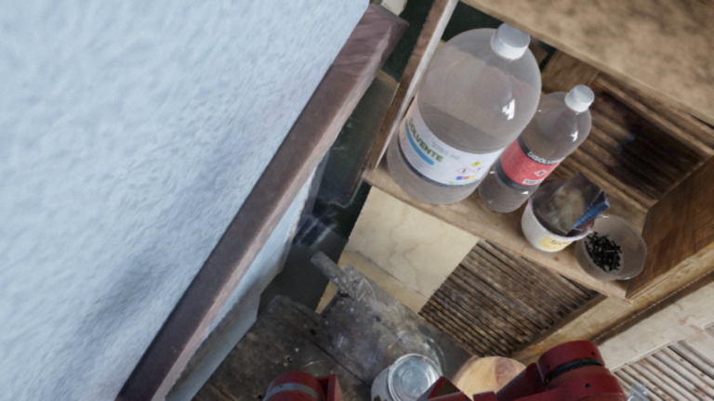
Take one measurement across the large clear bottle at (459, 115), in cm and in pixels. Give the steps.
Actual size ~ 13.9 cm
Opposite edges: (418, 90), (508, 145)
Apparent size = sqrt((508 - 418)**2 + (145 - 90)**2) = 105 px
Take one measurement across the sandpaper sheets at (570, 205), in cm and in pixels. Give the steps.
Actual size ~ 5.0 cm
Opposite edges: (556, 191), (581, 216)
Apparent size = sqrt((581 - 556)**2 + (216 - 191)**2) = 35 px
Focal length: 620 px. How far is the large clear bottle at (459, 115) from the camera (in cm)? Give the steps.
Depth = focal length * actual size / apparent size = 620 * 13.9 / 105 = 82.1 cm
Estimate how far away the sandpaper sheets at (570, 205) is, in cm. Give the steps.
Depth = focal length * actual size / apparent size = 620 * 5.0 / 35 = 88.6 cm
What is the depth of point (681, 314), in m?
1.18
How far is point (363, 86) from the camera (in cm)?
83.5
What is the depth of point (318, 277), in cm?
210.1
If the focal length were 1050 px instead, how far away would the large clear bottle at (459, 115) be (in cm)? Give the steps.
Depth = focal length * actual size / apparent size = 1050 * 13.9 / 105 = 139.0 cm
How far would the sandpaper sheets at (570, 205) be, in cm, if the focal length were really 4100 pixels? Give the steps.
Depth = focal length * actual size / apparent size = 4100 * 5.0 / 35 = 585.7 cm
